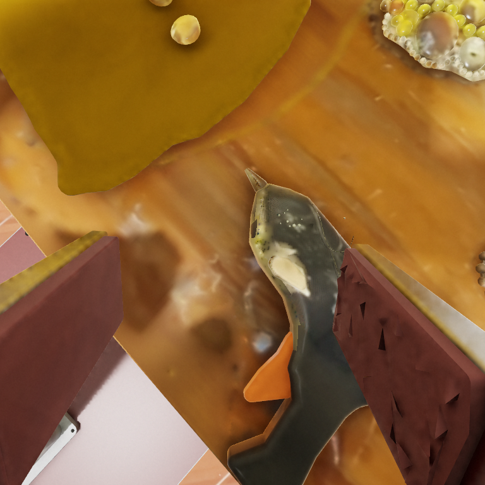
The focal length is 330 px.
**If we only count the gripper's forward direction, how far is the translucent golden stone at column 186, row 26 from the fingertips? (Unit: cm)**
13.4 cm

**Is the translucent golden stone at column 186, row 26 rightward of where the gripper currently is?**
no

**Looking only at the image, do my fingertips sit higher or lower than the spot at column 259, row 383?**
higher

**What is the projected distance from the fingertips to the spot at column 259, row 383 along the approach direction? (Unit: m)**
0.050 m

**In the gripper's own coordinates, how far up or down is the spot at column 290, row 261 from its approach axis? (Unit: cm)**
down by 2.1 cm

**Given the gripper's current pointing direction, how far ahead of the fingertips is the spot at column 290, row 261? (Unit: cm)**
6.8 cm

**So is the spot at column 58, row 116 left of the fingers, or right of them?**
left

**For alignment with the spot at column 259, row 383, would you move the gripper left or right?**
right

